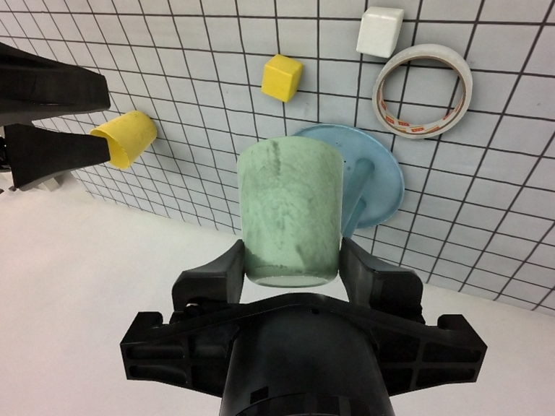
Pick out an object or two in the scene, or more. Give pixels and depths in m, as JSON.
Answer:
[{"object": "green cup", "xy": [280, 189], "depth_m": 0.181}, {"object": "white block", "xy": [384, 40], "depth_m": 0.278}, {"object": "yellow cup", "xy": [140, 128], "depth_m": 0.508}, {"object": "yellow block", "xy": [283, 76], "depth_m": 0.336}, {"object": "white tape roll", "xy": [397, 60], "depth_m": 0.293}]

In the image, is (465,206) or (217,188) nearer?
(465,206)

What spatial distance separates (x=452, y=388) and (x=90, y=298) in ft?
2.092

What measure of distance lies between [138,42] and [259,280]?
16.09 inches

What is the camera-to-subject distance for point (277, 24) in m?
0.337

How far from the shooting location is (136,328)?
0.128 meters

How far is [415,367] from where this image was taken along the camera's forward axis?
125 millimetres

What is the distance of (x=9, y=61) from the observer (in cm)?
16.0

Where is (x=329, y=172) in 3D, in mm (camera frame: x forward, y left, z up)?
(193, -32, 22)

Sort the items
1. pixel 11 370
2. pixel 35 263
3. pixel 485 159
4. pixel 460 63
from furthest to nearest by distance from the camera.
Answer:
pixel 35 263 > pixel 11 370 > pixel 485 159 > pixel 460 63

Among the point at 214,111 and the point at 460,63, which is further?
the point at 214,111

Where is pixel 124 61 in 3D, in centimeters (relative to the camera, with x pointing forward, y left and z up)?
(46.9, 23.0, 22.1)

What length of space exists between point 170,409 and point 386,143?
47.0cm

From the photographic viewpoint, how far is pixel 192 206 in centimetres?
67.5

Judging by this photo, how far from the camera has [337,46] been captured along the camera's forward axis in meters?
0.325

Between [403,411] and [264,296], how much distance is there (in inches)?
10.32

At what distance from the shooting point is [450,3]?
263mm

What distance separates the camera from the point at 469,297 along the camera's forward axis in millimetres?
491
